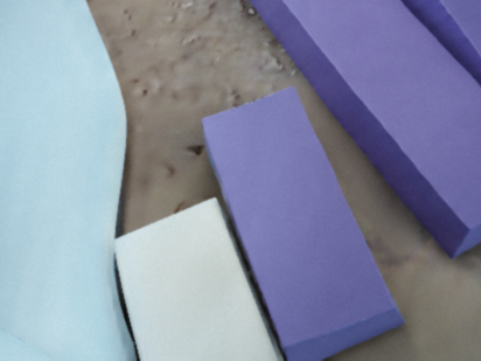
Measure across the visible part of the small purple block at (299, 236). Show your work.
Actual size ≈ 24.4 cm
Edge pixels: (242, 105), (348, 348)
Apparent size = √((348 - 242)² + (348 - 105)²) = 265 px
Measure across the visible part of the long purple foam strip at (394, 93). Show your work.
Actual size ≈ 12.6 cm
Edge pixels: (348, 134), (446, 50)
Apparent size = √((446 - 348)² + (134 - 50)²) = 129 px
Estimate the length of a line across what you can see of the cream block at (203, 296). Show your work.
Actual size ≈ 10.3 cm
Edge pixels: (131, 326), (249, 278)
Apparent size = √((249 - 131)² + (326 - 278)²) = 127 px
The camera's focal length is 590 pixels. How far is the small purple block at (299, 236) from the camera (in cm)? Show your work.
Depth = focal length · actual size / apparent size = 590 · 24.4 / 265 = 54.3 cm
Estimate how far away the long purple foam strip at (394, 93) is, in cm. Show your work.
Depth = focal length · actual size / apparent size = 590 · 12.6 / 129 = 57.6 cm
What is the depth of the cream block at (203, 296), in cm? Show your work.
Depth = focal length · actual size / apparent size = 590 · 10.3 / 127 = 47.9 cm
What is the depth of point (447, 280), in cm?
53.6
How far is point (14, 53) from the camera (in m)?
0.553
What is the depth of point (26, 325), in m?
0.467
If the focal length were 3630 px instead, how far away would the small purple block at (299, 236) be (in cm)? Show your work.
Depth = focal length · actual size / apparent size = 3630 · 24.4 / 265 = 334.2 cm
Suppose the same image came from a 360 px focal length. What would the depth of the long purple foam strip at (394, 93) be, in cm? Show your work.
Depth = focal length · actual size / apparent size = 360 · 12.6 / 129 = 35.2 cm
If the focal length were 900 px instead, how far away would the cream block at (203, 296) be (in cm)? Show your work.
Depth = focal length · actual size / apparent size = 900 · 10.3 / 127 = 73.0 cm
